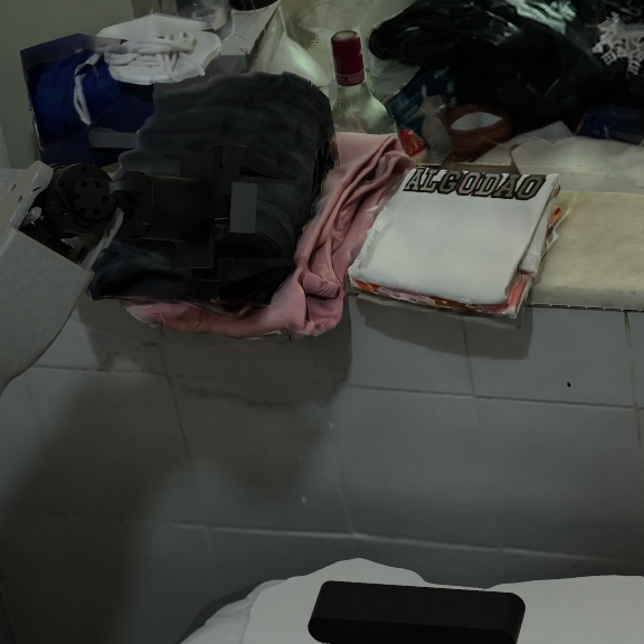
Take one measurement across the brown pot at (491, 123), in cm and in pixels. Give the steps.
True size ≈ 5.7 cm
Edge pixels: (477, 125), (518, 134)
Apparent size = sqrt((518 - 477)^2 + (134 - 125)^2) = 42 px
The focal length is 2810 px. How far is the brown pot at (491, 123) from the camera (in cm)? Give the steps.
Depth = focal length * true size / apparent size = 2810 * 5.7 / 42 = 381.4 cm
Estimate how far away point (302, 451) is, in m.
2.993
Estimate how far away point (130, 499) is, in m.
3.111
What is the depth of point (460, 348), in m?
2.840
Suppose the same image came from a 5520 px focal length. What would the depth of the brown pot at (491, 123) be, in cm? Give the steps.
Depth = focal length * true size / apparent size = 5520 * 5.7 / 42 = 749.1 cm
